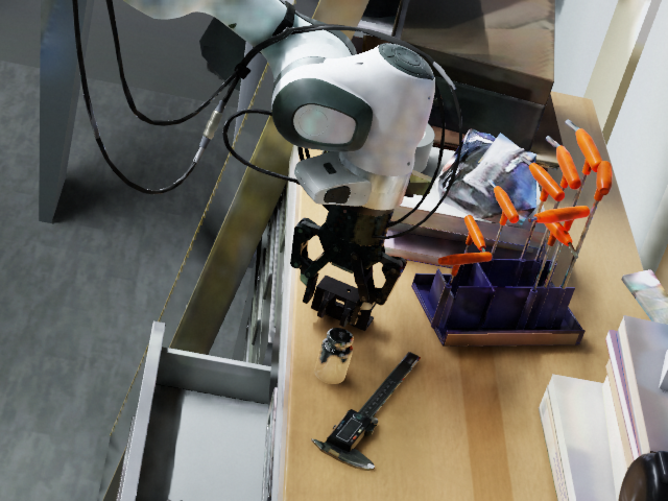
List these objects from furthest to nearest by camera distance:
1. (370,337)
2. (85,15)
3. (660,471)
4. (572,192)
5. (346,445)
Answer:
(85,15) → (572,192) → (370,337) → (346,445) → (660,471)

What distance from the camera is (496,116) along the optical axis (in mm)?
2139

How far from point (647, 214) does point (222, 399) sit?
141.4 centimetres

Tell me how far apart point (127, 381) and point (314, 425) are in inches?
59.23

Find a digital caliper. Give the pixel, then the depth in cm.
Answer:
[332,447], 161.0 cm

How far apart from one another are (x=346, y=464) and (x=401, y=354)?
23.0cm

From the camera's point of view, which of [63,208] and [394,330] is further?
[63,208]

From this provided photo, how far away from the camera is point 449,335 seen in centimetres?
181.1

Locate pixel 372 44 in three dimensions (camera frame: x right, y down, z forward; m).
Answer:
(0.062, -0.336, 2.353)

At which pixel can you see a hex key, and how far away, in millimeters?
(571, 175), 1811 millimeters

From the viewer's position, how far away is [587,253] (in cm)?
208.9

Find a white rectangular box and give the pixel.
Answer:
(578,418)

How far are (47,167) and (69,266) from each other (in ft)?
0.801

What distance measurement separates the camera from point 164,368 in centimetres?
199.6

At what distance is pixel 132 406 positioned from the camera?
8.962ft

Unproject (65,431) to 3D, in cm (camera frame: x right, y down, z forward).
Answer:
(-54.2, 36.5, 291.5)

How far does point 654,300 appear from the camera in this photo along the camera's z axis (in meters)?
2.010

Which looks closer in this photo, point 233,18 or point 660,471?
point 660,471

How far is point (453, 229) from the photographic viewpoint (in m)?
1.955

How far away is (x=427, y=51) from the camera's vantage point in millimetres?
2106
